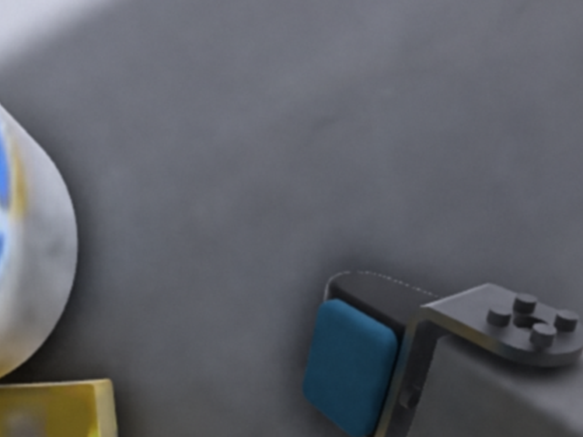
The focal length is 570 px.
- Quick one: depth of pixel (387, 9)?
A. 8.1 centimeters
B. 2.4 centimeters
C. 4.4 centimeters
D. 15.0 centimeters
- D.
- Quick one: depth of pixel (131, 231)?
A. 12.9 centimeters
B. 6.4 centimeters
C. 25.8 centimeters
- A.
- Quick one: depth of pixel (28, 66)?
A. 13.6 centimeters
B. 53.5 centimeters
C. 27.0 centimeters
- A.
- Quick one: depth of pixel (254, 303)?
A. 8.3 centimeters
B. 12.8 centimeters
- B.
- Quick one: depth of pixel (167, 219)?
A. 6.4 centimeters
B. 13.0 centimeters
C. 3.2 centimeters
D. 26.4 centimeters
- B.
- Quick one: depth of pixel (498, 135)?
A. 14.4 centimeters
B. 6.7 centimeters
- A.
